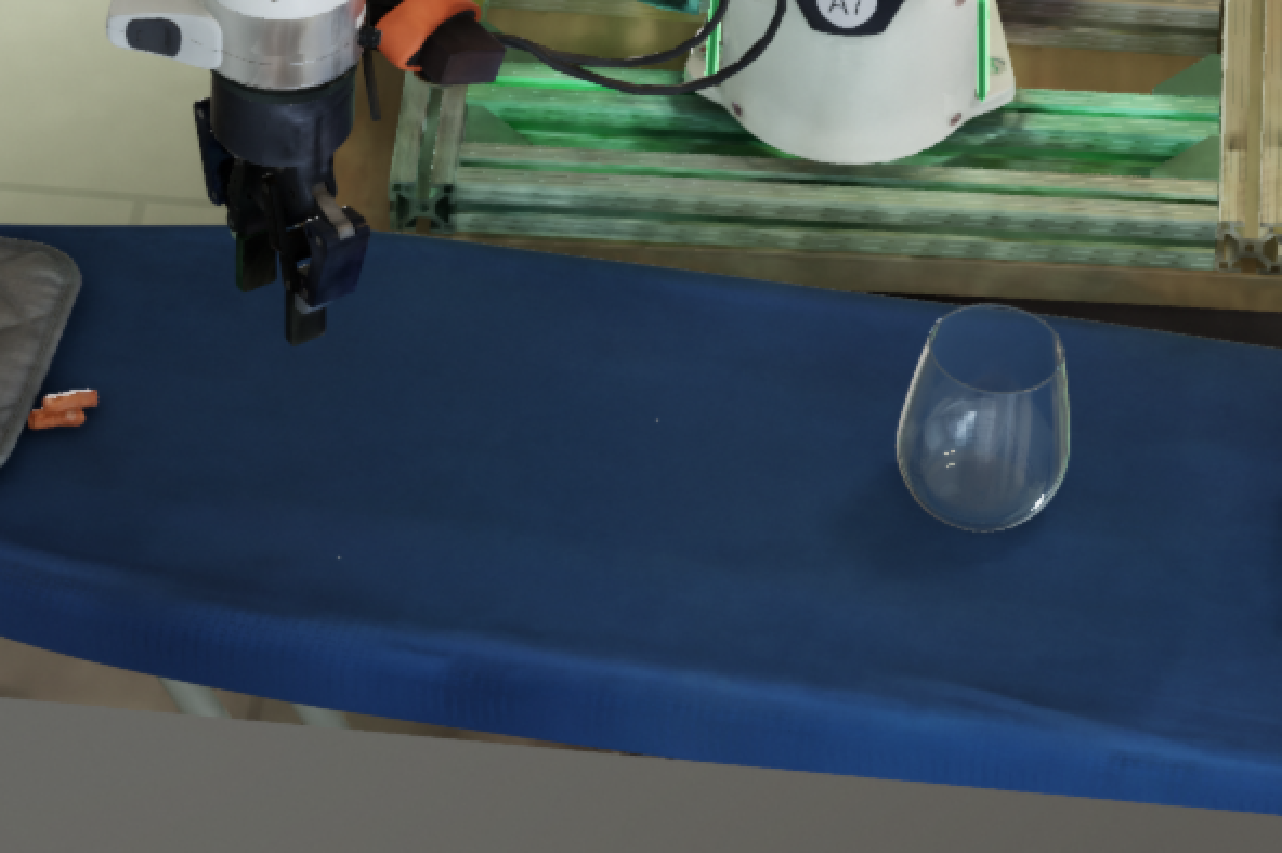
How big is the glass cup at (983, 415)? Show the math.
Physical span ≈ 11.9 cm
Edge pixels: (983, 303), (983, 530)
Span in pixels = 530 - 303 = 227 px
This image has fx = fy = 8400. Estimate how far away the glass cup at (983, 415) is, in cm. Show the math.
Depth = focal length × physical span / span in pixels = 8400 × 11.9 / 227 = 440.4 cm
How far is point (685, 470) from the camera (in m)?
4.466
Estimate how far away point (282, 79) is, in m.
4.278
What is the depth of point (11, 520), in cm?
443.5
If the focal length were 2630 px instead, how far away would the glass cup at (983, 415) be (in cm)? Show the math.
Depth = focal length × physical span / span in pixels = 2630 × 11.9 / 227 = 137.9 cm
